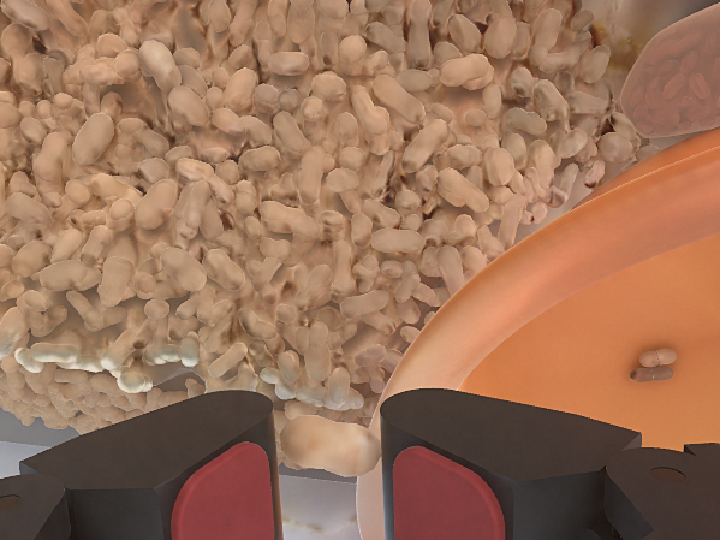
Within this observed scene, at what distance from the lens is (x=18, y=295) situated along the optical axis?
0.388m

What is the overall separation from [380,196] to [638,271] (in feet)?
0.692

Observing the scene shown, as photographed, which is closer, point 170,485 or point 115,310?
point 170,485

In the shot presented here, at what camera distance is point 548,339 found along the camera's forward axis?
20.56 inches

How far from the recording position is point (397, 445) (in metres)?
0.149

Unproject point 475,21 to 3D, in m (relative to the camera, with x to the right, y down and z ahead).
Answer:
(0.067, -0.145, 0.385)

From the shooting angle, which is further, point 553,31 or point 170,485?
point 553,31

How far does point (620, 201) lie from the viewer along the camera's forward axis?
240 mm

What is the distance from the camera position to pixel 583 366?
0.532 m

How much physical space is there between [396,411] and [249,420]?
3.5 cm

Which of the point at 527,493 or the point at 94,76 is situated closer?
the point at 527,493

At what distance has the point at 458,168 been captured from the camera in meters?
0.400

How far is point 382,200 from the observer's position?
403 mm

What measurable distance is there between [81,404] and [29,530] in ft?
1.461

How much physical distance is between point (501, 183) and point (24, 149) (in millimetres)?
288

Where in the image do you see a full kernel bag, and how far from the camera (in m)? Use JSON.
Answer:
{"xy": [677, 89], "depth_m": 0.381}

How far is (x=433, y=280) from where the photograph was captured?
46.6 centimetres

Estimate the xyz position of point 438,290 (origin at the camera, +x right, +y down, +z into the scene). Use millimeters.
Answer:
(50, 13, 423)
